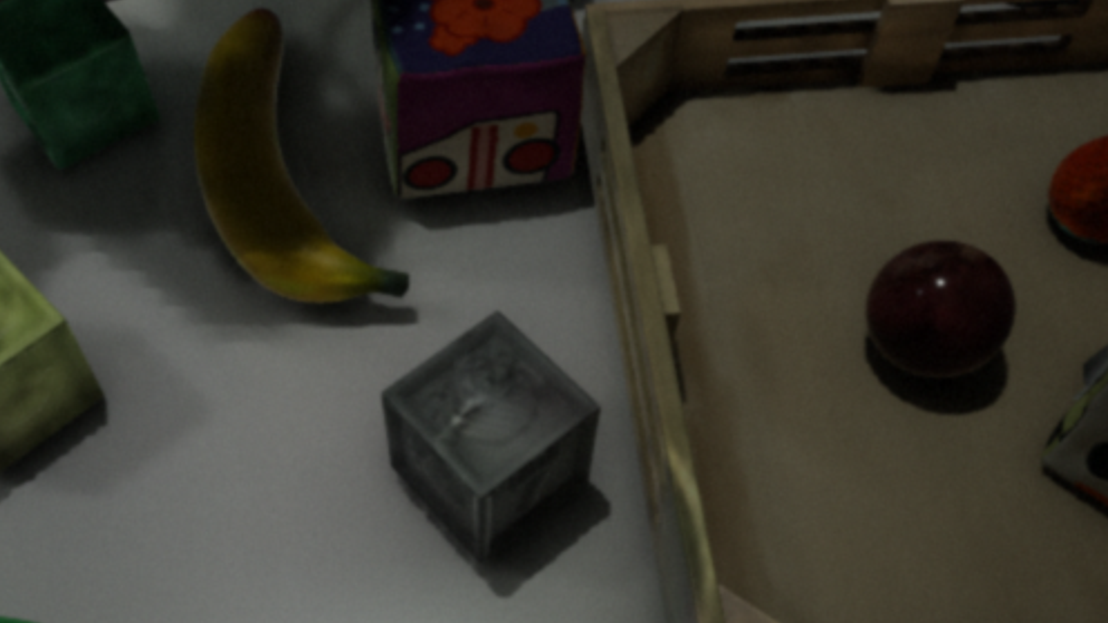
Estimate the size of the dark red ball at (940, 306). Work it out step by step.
Real size ≈ 4.9 cm
Edge pixels: (940, 241), (940, 376)
Apparent size = 376 − 241 = 135 px
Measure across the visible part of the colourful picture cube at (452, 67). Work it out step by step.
Real size ≈ 8.2 cm
Edge pixels: (375, 76), (585, 52)
Apparent size = √((585 − 375)² + (76 − 52)²) = 211 px
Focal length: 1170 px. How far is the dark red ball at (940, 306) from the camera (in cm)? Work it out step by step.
Depth = focal length × real size ÷ apparent size = 1170 × 4.9 ÷ 135 = 42.5 cm
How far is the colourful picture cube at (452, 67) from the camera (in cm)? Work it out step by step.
Depth = focal length × real size ÷ apparent size = 1170 × 8.2 ÷ 211 = 45.5 cm
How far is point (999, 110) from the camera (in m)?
0.52
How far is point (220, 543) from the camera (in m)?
0.43
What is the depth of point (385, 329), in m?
0.48
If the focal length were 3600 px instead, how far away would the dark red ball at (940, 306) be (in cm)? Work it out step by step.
Depth = focal length × real size ÷ apparent size = 3600 × 4.9 ÷ 135 = 130.7 cm
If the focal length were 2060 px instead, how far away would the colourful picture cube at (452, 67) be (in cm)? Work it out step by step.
Depth = focal length × real size ÷ apparent size = 2060 × 8.2 ÷ 211 = 80.1 cm
